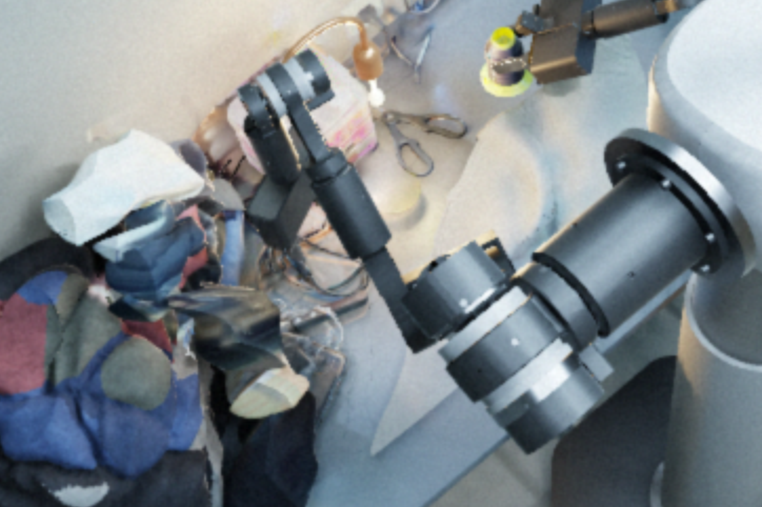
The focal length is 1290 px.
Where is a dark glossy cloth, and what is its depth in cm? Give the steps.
Pixel: (249, 325)
Edge pixels: (223, 284), (230, 370)
Span in the image = sqrt((230 - 223)^2 + (370 - 284)^2) = 86 px
True span ≈ 11.4 cm
Depth = focal length * true span / span in the image = 1290 * 11.4 / 86 = 171.0 cm
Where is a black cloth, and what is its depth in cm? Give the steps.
Pixel: (274, 487)
Edge pixels: (240, 452), (317, 460)
Span in the image = sqrt((317 - 240)^2 + (460 - 452)^2) = 77 px
True span ≈ 10.7 cm
Depth = focal length * true span / span in the image = 1290 * 10.7 / 77 = 179.3 cm
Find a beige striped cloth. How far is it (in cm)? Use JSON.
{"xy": [257, 388], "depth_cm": 169.9}
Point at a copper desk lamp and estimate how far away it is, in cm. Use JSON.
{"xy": [327, 264], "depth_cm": 193.3}
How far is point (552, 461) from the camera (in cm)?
238.8
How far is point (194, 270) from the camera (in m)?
1.789
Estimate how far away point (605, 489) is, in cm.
233.8
